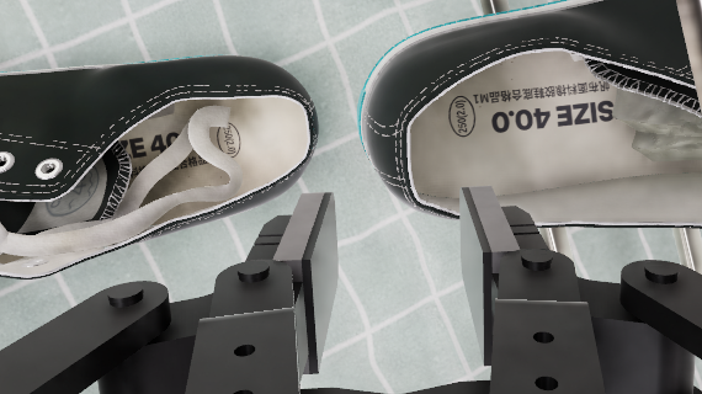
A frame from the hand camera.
### Is the spot at column 315, row 384 to the gripper's left or to its right?
A: right
B: left
B

### How much approach distance remains between the fingertips and the spot at column 521, row 160?
A: 118 mm
B: 68 mm
A

### Would you need to slide right to line up with the spot at column 521, row 160?
A: Yes
B: No
A

### Along the gripper's axis, how far is the spot at column 315, row 384 ahead of the jaws?
A: 49 mm
B: 92 mm
C: 26 mm
D: 173 mm
D

